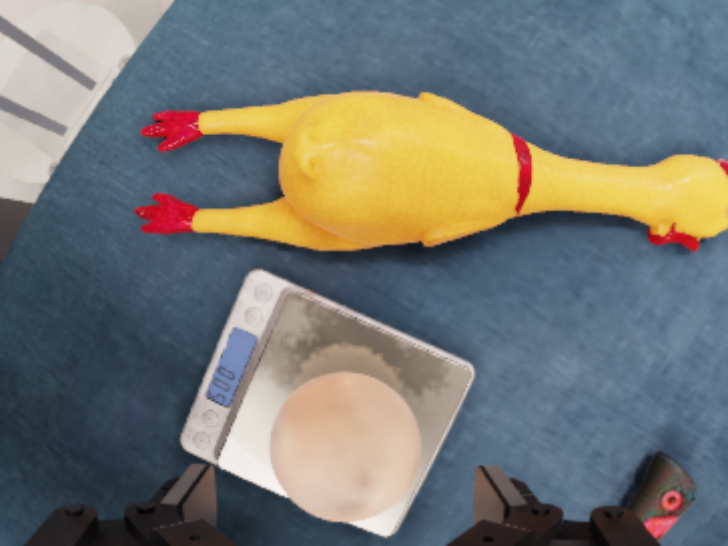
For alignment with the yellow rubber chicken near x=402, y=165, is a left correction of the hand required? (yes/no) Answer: no
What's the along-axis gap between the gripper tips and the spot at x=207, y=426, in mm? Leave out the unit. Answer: 100
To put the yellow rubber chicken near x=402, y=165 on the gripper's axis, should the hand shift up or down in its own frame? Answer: up
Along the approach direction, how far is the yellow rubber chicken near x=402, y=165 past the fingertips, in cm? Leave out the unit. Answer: 4.7
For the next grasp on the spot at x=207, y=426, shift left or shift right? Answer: left
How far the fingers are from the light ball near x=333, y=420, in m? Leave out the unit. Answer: 0.030
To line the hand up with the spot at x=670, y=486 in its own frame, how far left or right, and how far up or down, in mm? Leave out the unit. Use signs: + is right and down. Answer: 177, 44
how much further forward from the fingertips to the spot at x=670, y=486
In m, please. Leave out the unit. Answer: 0.082
